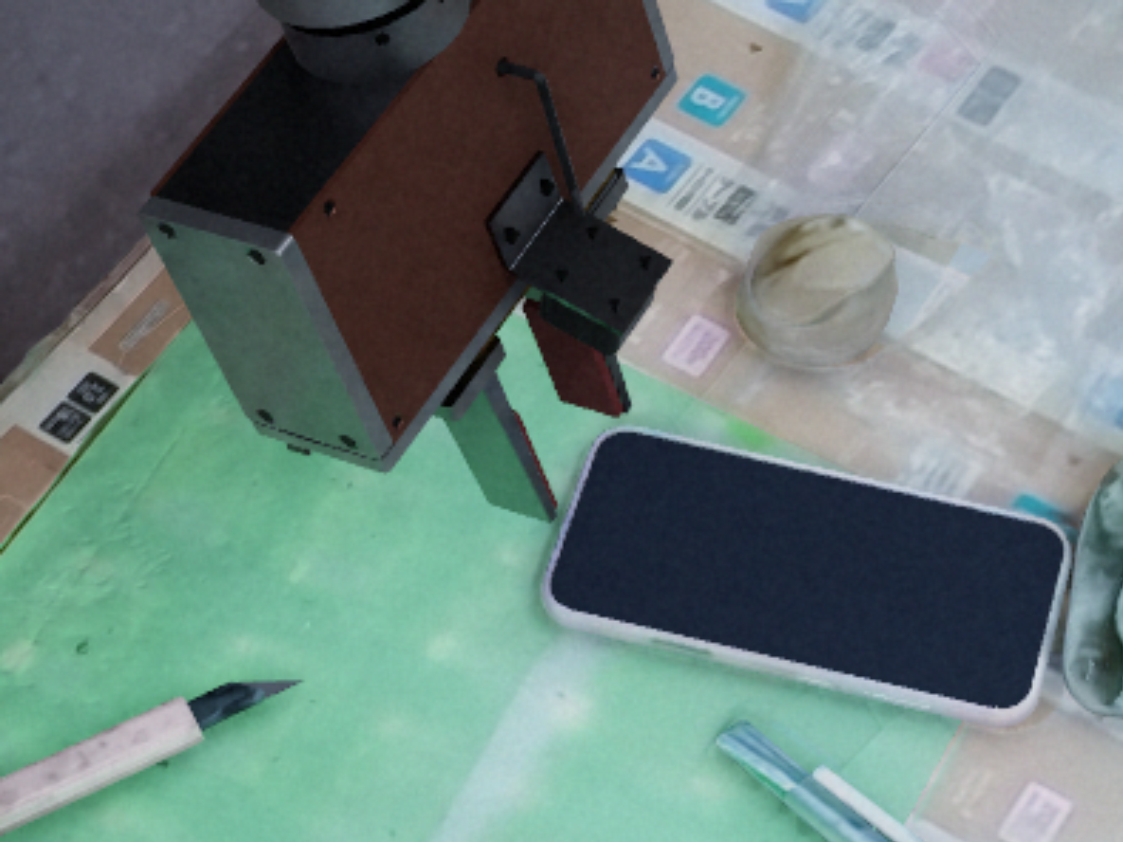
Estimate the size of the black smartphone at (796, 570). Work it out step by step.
Physical size ≈ 16.5 cm
Edge pixels: (565, 517), (1054, 631)
Apparent size = √((1054 − 565)² + (631 − 517)²) = 502 px
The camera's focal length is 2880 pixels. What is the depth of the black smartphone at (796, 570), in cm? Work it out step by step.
Distance = focal length × physical size / apparent size = 2880 × 16.5 / 502 = 94.7 cm
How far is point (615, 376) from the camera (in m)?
0.836
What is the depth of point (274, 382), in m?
0.718
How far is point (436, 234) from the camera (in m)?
0.719
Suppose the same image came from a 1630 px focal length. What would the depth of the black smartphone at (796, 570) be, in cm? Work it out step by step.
Distance = focal length × physical size / apparent size = 1630 × 16.5 / 502 = 53.6 cm
